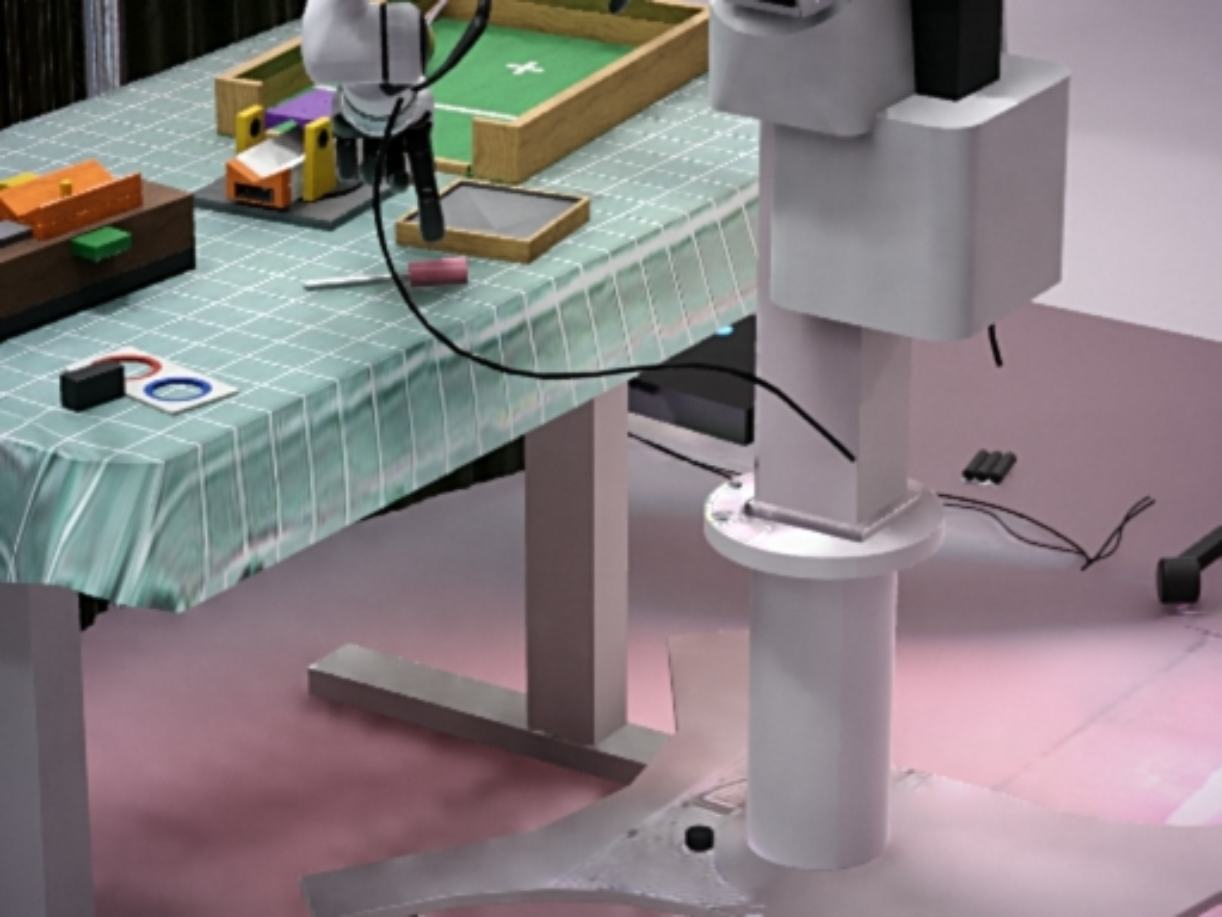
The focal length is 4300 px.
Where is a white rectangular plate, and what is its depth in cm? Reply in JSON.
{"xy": [89, 385], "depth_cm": 314.2}
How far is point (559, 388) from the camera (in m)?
3.412
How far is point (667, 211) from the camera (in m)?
3.563
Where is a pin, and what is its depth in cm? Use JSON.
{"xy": [440, 273], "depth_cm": 337.8}
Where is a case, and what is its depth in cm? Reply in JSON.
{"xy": [168, 211], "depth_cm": 338.8}
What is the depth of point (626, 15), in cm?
397.7
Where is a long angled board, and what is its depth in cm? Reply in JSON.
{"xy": [75, 189], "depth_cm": 335.9}
